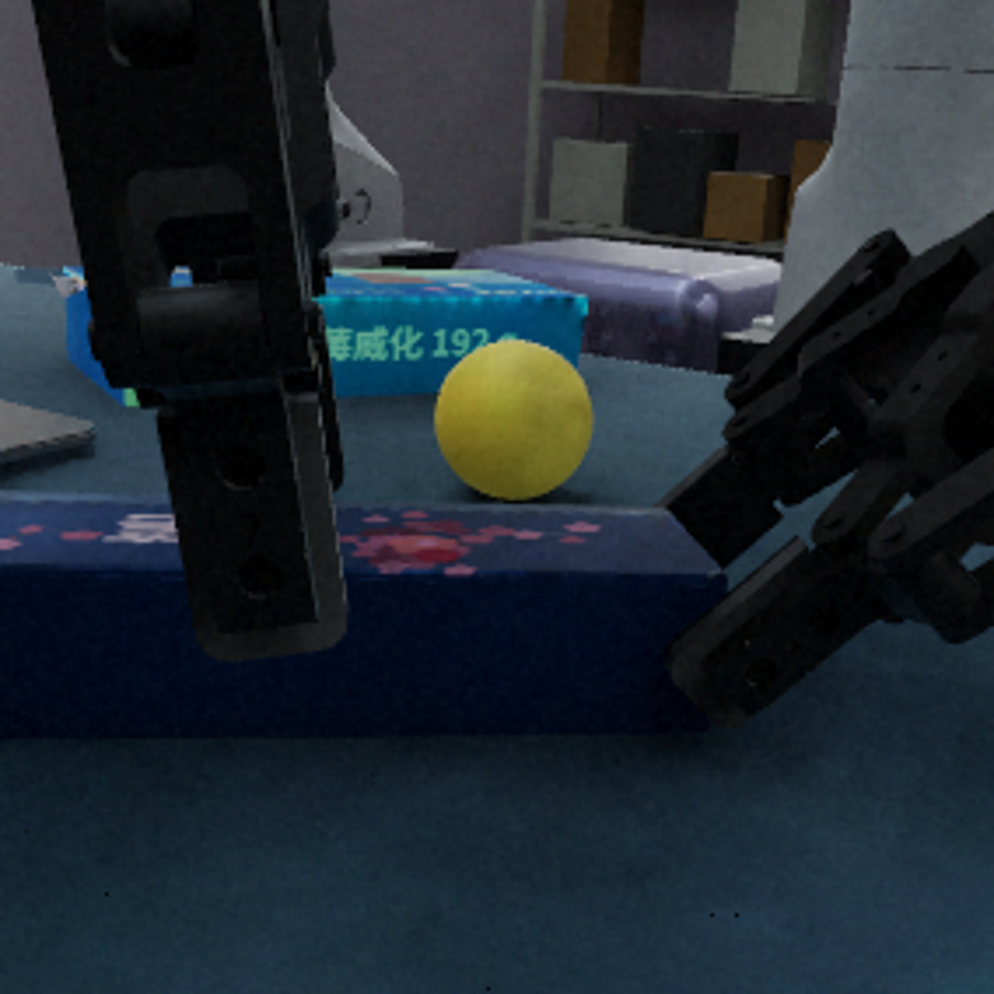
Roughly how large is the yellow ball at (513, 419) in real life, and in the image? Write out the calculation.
Physical size ≈ 5.0 cm
Endpoints: (458, 364), (570, 475)
Size in pixels = sqrt((570 - 458)^2 + (475 - 364)^2) = 158 px
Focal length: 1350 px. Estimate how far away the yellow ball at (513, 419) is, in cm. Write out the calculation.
Distance = focal length * physical size / size in pixels = 1350 * 5.0 / 158 = 42.7 cm
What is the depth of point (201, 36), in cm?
14.8
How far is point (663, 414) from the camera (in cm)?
59.1
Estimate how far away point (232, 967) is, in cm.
19.7
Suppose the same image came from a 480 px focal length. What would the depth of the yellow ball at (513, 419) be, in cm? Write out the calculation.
Distance = focal length * physical size / size in pixels = 480 * 5.0 / 158 = 15.2 cm
